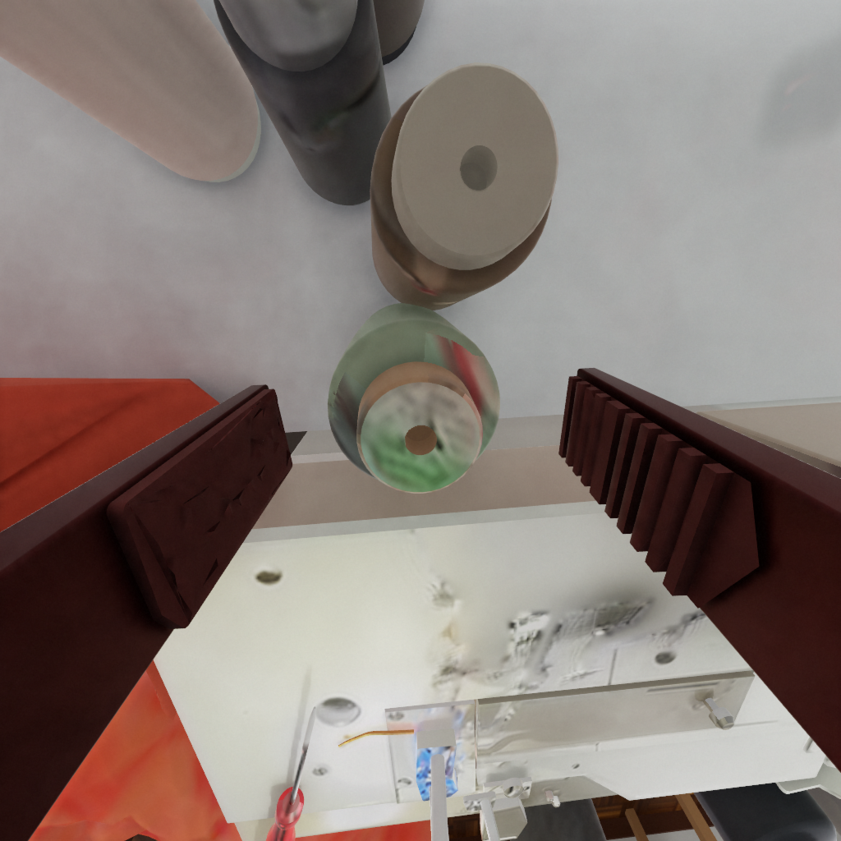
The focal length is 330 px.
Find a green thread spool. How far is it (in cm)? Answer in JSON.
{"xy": [399, 369], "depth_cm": 7.6}
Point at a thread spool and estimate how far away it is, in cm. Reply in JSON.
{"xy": [428, 225], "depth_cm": 6.6}
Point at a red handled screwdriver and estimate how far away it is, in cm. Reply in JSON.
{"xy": [287, 807], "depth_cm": 13.6}
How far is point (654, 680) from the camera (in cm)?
13.9
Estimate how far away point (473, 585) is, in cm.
11.3
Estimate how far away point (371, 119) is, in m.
0.10
